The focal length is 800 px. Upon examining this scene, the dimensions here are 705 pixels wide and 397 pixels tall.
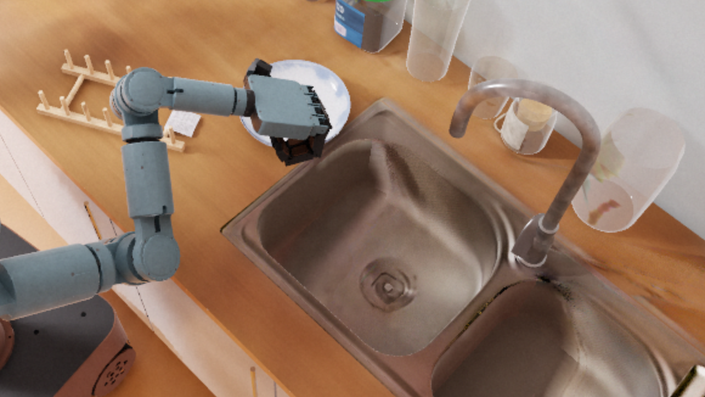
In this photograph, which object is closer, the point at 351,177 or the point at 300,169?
the point at 300,169

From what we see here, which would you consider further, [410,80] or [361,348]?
[410,80]

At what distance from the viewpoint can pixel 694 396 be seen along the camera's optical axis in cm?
127.4

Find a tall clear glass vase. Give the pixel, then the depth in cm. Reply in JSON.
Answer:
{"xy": [434, 21], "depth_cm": 142.6}

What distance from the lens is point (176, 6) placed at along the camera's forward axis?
1640 mm

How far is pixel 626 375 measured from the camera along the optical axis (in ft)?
4.59

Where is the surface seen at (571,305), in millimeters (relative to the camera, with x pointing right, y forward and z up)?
(385, 1397, -186)

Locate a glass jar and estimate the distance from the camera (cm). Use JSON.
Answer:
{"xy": [520, 126], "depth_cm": 144.4}

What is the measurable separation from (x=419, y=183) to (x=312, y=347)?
0.42 m

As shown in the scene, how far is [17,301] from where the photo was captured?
1.02 meters

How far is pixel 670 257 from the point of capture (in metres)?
1.42

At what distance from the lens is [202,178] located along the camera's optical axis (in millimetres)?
1433

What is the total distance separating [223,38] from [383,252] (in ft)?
1.76

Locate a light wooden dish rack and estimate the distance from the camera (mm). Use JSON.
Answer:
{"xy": [66, 68], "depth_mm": 1521}

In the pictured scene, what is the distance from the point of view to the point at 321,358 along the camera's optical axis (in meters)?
1.28

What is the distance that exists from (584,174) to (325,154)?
1.666ft

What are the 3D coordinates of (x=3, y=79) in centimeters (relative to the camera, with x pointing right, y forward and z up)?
(-66.3, 151.4, 22.5)

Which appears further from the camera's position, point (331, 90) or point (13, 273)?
point (331, 90)

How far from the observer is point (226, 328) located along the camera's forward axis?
1.29 metres

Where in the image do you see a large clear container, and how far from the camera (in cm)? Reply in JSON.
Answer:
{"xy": [629, 190], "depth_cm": 130.3}

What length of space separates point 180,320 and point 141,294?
0.19 m
